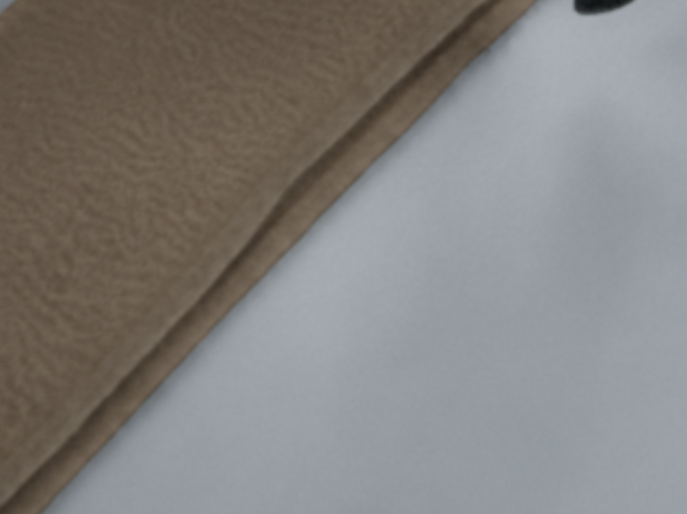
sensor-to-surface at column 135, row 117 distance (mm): 798
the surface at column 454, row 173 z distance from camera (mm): 786
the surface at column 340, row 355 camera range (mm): 751
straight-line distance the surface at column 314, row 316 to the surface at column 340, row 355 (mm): 20
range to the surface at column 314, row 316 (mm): 760
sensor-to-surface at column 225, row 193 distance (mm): 777
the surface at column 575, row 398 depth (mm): 737
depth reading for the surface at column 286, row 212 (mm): 778
